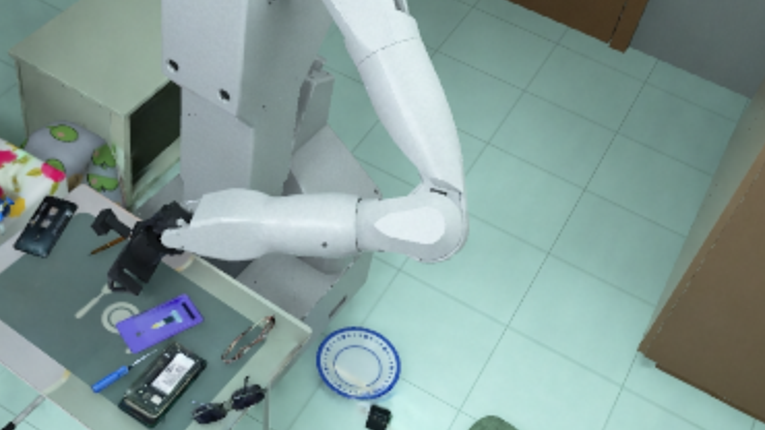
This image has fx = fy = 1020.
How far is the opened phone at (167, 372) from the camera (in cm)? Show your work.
Actual size: about 13.9 cm
Edge pixels: (138, 406), (189, 349)
Size in pixels = sqrt((189 - 138)^2 + (406 - 349)^2) = 76 px
Distance from the camera = focal length * actual size / size in pixels = 1020 * 13.9 / 76 = 186.6 cm
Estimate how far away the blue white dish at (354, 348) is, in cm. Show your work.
Actual size: about 21.1 cm
Edge pixels: (316, 363), (401, 363)
Size in pixels = 401 - 316 = 85 px
Distance from the camera = focal length * actual size / size in pixels = 1020 * 21.1 / 85 = 253.2 cm
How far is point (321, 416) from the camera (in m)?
2.41
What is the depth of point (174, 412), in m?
1.76
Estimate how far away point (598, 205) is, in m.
2.98
